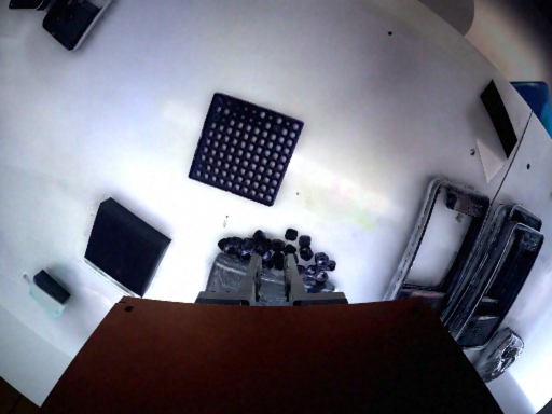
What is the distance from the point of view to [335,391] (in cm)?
7.2

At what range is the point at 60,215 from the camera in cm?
24.4

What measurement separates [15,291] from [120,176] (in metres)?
0.341

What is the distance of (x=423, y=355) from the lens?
0.082m

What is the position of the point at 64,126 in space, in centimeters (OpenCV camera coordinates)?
(-22.4, -8.5, 21.4)

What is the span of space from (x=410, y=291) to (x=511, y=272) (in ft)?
0.532

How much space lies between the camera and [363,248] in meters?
0.256

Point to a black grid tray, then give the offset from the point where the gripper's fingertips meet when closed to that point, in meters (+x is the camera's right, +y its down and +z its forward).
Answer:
(222,156), offset (-0.043, -0.086, 0.024)

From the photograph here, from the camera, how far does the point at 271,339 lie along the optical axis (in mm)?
97

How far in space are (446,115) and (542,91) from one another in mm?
753

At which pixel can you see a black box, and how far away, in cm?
(109, 245), 23.2 cm

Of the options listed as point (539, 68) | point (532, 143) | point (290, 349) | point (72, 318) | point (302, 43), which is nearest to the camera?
point (290, 349)

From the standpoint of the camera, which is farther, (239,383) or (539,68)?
(539,68)

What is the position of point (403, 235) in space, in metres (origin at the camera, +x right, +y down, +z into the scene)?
(0.130, 0.029, 0.252)

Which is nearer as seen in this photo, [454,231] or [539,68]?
[454,231]

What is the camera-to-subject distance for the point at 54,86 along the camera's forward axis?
0.656ft

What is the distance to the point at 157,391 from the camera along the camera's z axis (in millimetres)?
68

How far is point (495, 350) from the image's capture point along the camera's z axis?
303mm

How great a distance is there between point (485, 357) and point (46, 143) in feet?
2.318
